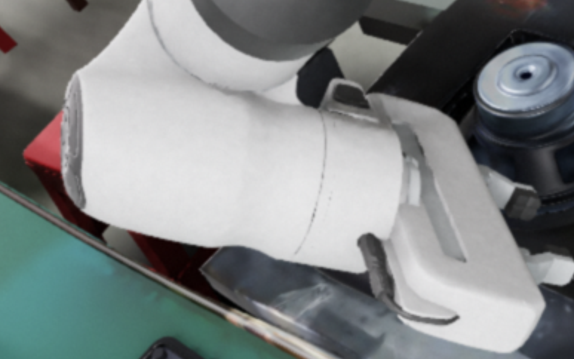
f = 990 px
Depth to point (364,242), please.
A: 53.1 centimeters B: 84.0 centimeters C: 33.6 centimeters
A

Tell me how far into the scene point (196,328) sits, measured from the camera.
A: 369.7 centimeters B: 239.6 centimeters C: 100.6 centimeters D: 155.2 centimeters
C

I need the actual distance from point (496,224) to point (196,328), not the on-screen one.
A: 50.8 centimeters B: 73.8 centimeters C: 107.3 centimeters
A

